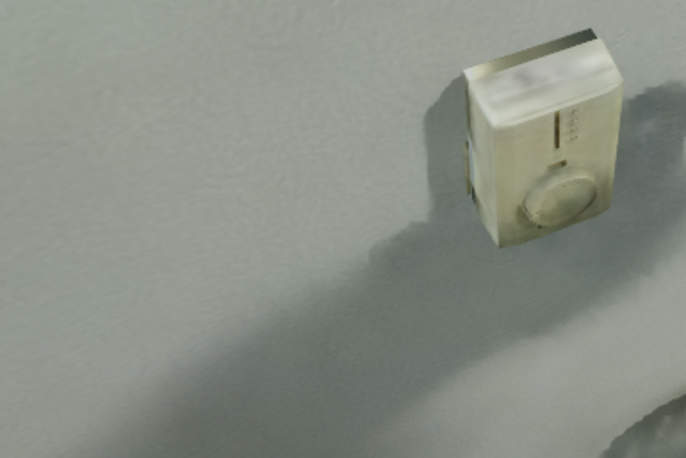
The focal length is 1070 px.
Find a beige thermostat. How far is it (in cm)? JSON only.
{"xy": [517, 95], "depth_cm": 51.9}
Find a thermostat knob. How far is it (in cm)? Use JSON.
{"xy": [567, 184], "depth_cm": 55.3}
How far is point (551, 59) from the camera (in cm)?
53.0
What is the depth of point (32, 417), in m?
0.630
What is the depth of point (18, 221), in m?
0.501
